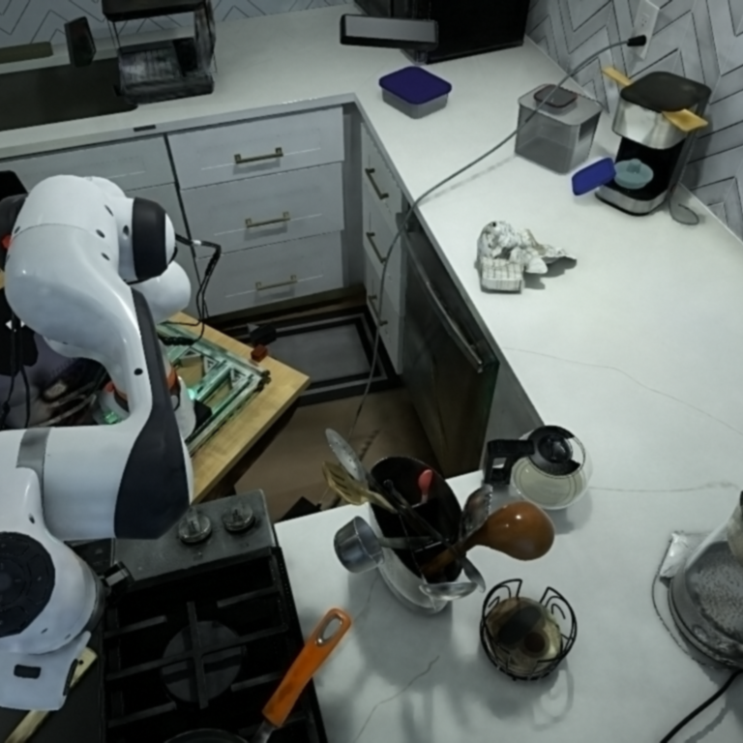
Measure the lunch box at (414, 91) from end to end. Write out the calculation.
Actual size ~ 19.6 cm
Endpoints: (384, 76), (443, 107)
Size in the image = sqrt((443 - 384)**2 + (107 - 76)**2) = 67 px
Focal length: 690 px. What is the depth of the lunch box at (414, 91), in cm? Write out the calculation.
Distance from the camera = focal length * actual size / size in the image = 690 * 19.6 / 67 = 201.9 cm
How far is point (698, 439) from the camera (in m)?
1.196
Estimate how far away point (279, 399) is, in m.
1.547
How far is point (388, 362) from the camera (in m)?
2.557
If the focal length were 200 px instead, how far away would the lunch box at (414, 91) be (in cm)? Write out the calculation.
Distance from the camera = focal length * actual size / size in the image = 200 * 19.6 / 67 = 58.5 cm
